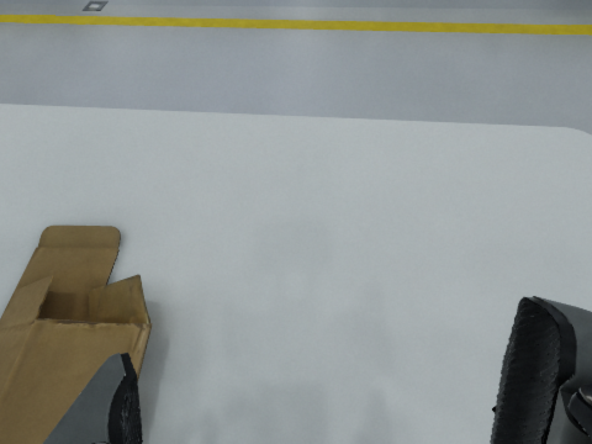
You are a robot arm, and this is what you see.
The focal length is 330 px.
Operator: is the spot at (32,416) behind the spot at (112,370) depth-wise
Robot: Yes
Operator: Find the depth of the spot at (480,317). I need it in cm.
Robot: 26.3 cm.
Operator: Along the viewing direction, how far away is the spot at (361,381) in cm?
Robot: Somewhere near 23.6 cm.
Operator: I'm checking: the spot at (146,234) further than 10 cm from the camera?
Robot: Yes
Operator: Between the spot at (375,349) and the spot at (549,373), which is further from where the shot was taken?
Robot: That would be the spot at (375,349).
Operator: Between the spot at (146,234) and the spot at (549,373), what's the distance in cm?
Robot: 29.7 cm or so.
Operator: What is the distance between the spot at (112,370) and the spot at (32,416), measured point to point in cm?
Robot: I'd say 16.1 cm.
